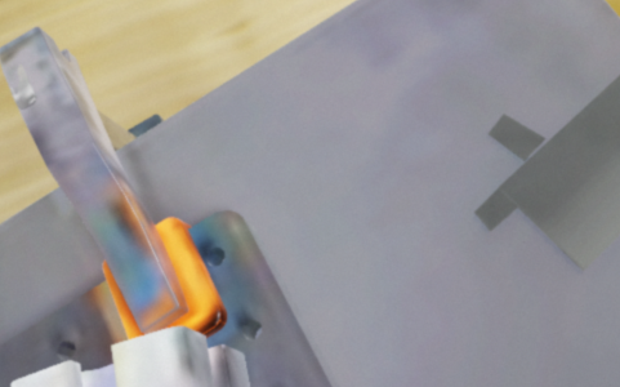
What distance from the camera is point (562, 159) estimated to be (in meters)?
0.273

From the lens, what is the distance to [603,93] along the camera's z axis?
276 millimetres

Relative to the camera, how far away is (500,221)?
27.3 centimetres

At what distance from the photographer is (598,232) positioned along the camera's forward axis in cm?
26.4

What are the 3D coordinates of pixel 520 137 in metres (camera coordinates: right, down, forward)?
(0.064, -0.017, 0.279)

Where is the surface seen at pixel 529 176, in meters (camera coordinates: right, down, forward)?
(0.066, -0.005, 0.275)

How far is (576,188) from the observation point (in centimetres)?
26.9

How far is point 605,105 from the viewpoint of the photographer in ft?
0.900

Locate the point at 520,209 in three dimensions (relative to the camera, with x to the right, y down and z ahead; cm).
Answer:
(6.3, 0.5, 27.3)

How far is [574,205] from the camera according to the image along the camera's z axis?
0.268 metres

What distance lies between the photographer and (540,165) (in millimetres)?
275

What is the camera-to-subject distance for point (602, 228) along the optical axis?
0.264 m
